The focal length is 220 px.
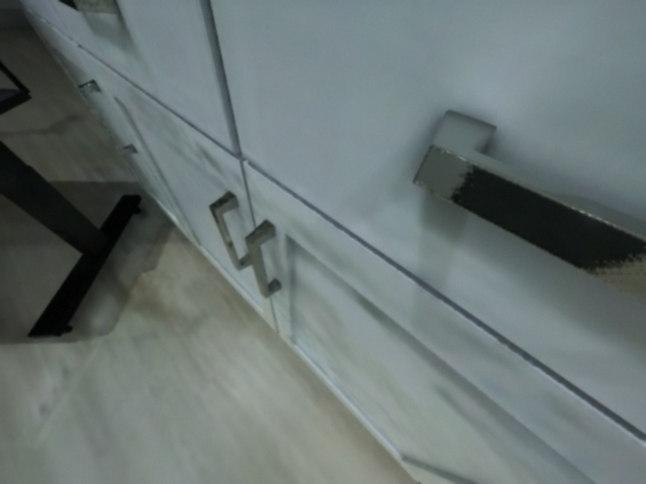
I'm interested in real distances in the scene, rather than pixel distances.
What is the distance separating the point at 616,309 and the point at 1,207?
6.104 feet

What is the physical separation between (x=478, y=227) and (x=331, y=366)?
1.502ft

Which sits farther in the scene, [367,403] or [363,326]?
[367,403]

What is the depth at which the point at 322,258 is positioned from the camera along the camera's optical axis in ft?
0.672

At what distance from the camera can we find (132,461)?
0.552m

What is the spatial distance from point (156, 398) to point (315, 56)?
0.903 metres

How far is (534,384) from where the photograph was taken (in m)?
0.121

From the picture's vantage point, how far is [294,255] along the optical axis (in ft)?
0.882

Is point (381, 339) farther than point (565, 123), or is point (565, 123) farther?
point (381, 339)

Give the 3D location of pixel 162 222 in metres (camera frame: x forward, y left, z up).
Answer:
(1.042, 0.777, 0.095)

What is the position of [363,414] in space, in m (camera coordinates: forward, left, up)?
(0.504, -0.096, -0.405)

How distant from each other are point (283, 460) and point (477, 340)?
0.721 m

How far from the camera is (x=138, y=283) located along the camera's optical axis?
2.763 ft

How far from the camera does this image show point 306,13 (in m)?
0.093

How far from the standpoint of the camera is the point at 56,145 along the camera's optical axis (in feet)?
4.376

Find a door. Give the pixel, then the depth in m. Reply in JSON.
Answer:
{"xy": [71, 52], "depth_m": 0.436}

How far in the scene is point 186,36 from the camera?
0.154m

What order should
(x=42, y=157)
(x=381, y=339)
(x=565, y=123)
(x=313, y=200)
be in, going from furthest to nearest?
1. (x=42, y=157)
2. (x=381, y=339)
3. (x=313, y=200)
4. (x=565, y=123)
